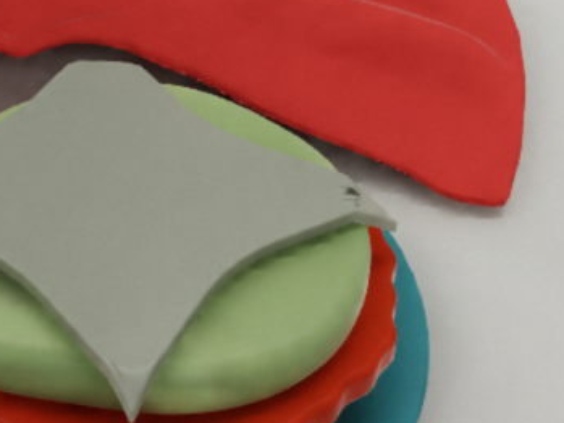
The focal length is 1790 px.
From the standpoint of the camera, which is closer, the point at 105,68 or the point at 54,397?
the point at 54,397

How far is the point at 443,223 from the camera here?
1.000ft

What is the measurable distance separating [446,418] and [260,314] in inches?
1.86

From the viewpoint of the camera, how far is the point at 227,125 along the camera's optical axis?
0.276 metres

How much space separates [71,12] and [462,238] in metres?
0.081

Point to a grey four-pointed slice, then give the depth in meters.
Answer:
(128,260), 0.244 meters

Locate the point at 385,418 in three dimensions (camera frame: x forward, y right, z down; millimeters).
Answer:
(263, 15, 30)

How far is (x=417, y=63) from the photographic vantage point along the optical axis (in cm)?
31.8

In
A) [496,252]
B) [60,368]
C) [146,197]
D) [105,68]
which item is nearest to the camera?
[60,368]

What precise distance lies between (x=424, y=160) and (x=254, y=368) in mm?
82

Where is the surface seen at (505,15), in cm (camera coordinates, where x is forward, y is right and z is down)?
(33.5, 4.2, -3.7)

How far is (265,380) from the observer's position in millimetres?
238

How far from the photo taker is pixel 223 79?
31.0cm

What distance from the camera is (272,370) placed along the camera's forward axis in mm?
238

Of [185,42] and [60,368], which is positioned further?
[185,42]

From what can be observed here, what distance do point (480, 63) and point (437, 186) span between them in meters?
0.027

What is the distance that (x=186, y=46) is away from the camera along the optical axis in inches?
12.37

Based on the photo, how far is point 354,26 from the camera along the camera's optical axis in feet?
1.048
